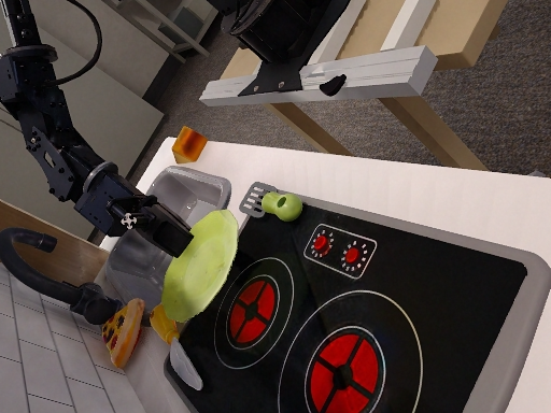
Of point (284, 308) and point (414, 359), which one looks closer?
point (414, 359)

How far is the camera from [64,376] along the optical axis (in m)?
0.404

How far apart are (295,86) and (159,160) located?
285 mm

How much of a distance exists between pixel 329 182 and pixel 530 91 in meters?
0.816

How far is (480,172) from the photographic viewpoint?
28.9 centimetres

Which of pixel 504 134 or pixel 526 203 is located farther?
pixel 504 134

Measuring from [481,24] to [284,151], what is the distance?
0.209 m

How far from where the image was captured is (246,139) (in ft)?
6.282

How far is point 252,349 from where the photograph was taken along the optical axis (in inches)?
13.99

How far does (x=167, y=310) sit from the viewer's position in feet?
1.309

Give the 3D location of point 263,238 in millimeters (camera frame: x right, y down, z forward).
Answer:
(-11, 28, 418)

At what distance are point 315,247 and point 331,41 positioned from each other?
0.306m

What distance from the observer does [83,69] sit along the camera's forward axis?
0.458 meters

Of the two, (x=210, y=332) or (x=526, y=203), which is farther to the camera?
(x=210, y=332)

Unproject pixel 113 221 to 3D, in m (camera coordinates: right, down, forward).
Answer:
(-0.142, 0.013, 0.422)

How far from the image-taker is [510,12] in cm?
117.1

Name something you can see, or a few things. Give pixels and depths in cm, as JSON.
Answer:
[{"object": "green plate", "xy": [210, 255], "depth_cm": 40.1}, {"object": "toy pizza slice", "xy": [123, 342], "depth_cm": 48.6}, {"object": "spatula", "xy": [277, 204], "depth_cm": 39.2}, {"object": "utensil", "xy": [166, 331], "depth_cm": 43.5}, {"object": "cheese wedge", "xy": [192, 151], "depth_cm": 62.9}]

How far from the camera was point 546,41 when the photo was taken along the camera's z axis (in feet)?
3.429
